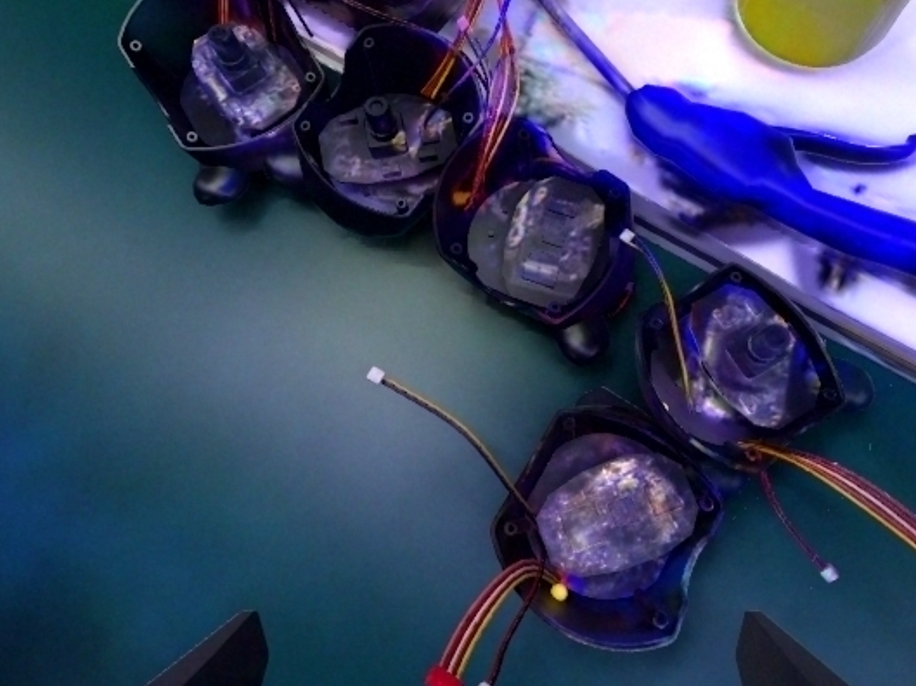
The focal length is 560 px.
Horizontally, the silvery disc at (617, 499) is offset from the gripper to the right.
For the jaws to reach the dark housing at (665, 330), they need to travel 72 millimeters right, 5 millimeters up and 157 millimeters forward.
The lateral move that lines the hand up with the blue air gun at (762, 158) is 118 millimeters right.
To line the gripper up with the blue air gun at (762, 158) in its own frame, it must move 75 millimeters up.
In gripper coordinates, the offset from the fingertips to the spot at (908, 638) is 172 millimeters right, 109 millimeters down and 86 millimeters forward.
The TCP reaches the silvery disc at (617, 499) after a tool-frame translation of 44 millimeters right, 46 millimeters down and 100 millimeters forward.
